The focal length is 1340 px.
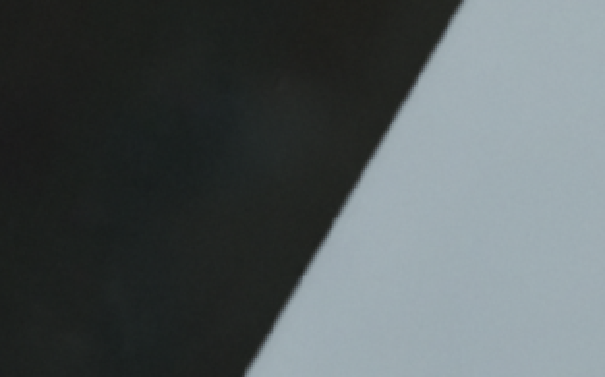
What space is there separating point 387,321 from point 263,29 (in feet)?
2.88

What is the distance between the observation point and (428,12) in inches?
40.66

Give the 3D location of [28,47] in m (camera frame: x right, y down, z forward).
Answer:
(-0.210, -0.108, 1.054)

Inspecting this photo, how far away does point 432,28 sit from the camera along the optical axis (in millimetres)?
1028

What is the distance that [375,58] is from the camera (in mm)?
1023

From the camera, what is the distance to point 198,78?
1.03m

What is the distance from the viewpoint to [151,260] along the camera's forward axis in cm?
98.5

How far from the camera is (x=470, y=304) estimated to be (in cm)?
17.3

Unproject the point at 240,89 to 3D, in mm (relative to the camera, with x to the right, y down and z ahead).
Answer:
(-46, -75, 1025)

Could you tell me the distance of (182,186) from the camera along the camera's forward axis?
3.290 ft

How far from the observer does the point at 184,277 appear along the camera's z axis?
0.98 metres

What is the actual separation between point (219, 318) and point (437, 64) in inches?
31.18

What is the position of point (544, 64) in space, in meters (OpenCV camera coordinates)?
(0.033, -0.017, 0.184)

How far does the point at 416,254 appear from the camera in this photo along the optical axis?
0.578 feet
